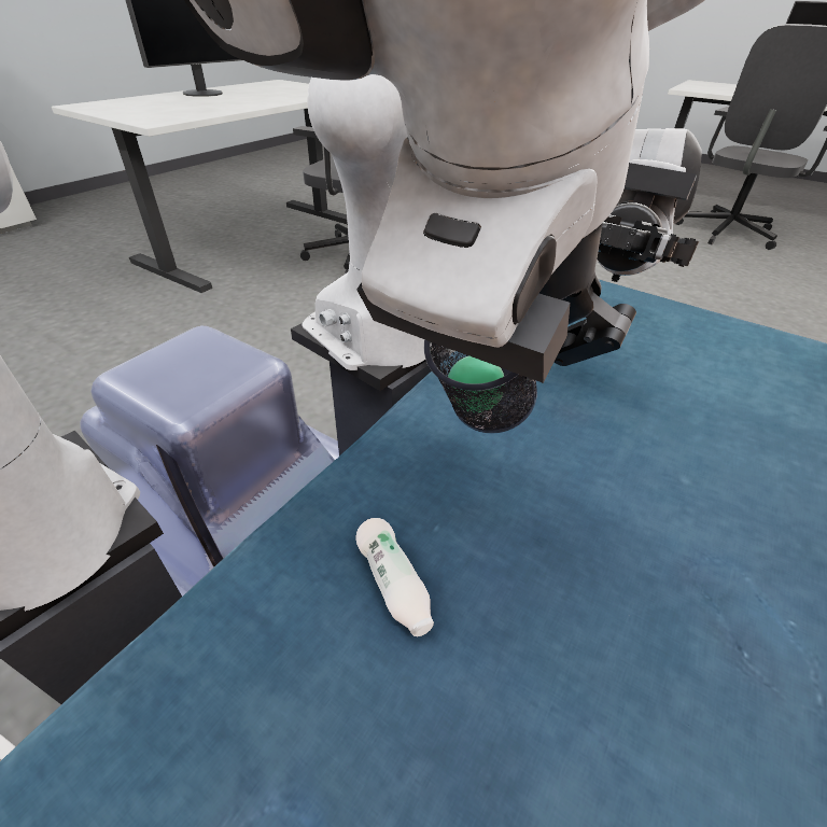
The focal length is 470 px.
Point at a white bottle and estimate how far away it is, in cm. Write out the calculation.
Pixel: (389, 558)
Opposite edges: (368, 520), (418, 621)
Apparent span = sqrt((418 - 368)^2 + (621 - 520)^2) = 113 px
True span: about 10.9 cm
Depth = focal length * true span / apparent span = 470 * 10.9 / 113 = 45.3 cm
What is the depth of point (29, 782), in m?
0.340
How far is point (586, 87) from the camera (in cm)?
14.3
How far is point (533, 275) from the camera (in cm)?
17.6
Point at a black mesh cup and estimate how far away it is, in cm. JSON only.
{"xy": [509, 411], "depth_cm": 40.7}
